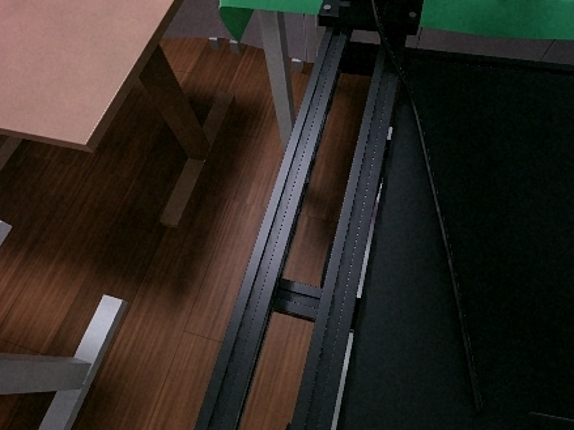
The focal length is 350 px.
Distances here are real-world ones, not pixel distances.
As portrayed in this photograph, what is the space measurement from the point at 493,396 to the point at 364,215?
0.18m

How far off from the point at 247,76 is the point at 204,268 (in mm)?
852

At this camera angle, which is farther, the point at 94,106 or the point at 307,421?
the point at 94,106

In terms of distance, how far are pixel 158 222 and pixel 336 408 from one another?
0.94 m

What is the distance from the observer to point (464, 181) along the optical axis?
36.4 cm

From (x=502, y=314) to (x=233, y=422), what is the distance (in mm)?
245

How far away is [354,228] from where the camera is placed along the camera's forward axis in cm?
33.4

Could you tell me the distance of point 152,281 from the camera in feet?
3.77

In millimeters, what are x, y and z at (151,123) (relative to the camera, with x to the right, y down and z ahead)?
(-565, -380, 1431)

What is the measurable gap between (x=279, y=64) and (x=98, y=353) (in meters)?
0.96

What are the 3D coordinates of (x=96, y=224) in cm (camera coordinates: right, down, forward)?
(-69.2, 3.3, 125.9)

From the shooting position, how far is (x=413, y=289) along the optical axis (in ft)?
1.06

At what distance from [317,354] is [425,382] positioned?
94 mm

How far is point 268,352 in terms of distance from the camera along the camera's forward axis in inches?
40.39

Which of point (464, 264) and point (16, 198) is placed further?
point (16, 198)

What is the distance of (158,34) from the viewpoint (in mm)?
782

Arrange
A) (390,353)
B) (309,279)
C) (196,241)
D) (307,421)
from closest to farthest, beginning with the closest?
1. (307,421)
2. (390,353)
3. (309,279)
4. (196,241)

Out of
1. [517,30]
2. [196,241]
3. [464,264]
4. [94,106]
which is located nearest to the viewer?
[464,264]

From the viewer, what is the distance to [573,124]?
37.8 cm

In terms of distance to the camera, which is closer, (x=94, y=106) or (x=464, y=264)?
(x=464, y=264)

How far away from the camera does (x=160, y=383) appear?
102.0 centimetres

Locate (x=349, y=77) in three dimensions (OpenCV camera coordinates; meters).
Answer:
(0.260, -0.570, 1.428)

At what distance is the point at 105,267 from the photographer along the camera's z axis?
3.892ft
